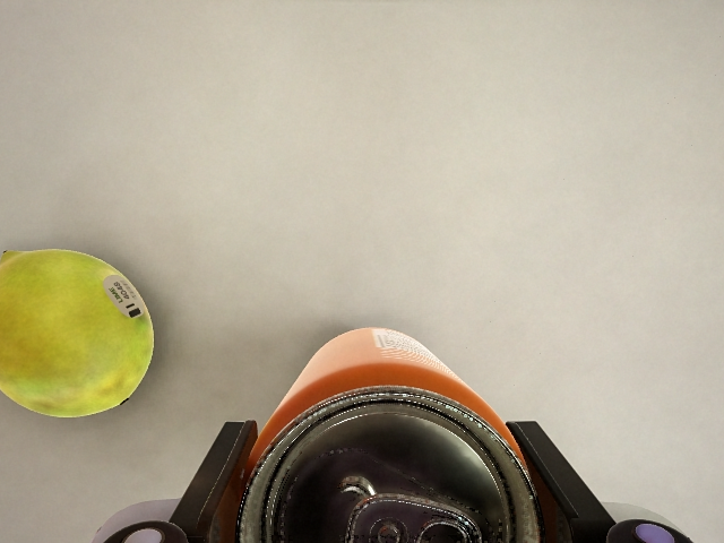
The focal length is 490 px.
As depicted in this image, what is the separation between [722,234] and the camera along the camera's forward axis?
8.44 inches

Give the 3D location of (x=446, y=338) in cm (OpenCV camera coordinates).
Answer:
(3.6, 2.9, 20.8)

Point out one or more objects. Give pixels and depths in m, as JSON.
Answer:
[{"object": "yellow green lime", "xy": [88, 361], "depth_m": 0.157}]

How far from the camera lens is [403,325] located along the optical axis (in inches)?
8.18

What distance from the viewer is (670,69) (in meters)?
0.215

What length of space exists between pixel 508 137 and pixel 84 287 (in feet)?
0.573

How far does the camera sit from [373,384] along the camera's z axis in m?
0.089

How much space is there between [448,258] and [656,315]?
93mm

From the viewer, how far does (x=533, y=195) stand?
0.212m

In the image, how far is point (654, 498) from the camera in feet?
0.688

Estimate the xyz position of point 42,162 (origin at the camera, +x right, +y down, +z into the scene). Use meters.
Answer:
(-0.134, -0.046, 0.204)

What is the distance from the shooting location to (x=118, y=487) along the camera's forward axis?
201 mm

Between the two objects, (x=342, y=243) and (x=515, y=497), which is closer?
(x=515, y=497)

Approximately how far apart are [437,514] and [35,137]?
21.5 centimetres

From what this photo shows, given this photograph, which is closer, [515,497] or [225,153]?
[515,497]

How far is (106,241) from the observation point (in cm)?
20.4

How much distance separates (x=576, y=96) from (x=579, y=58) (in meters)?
0.017
